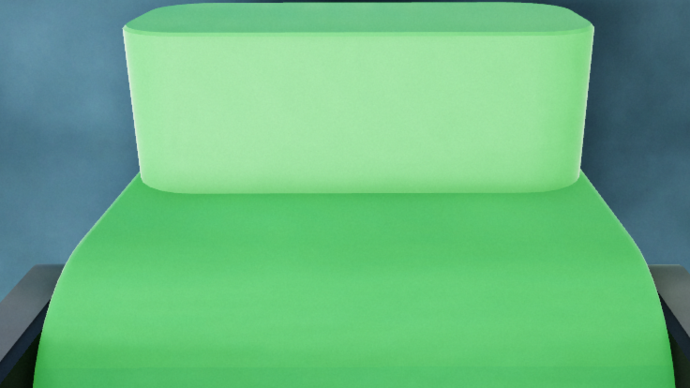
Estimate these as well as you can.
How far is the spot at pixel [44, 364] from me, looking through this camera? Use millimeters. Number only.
77

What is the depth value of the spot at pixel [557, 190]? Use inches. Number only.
4.0

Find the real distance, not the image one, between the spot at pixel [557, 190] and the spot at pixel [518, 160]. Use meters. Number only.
0.007

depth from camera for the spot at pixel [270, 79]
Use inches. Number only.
3.8

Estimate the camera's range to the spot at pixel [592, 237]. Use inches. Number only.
3.4

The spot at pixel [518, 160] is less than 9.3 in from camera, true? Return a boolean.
true

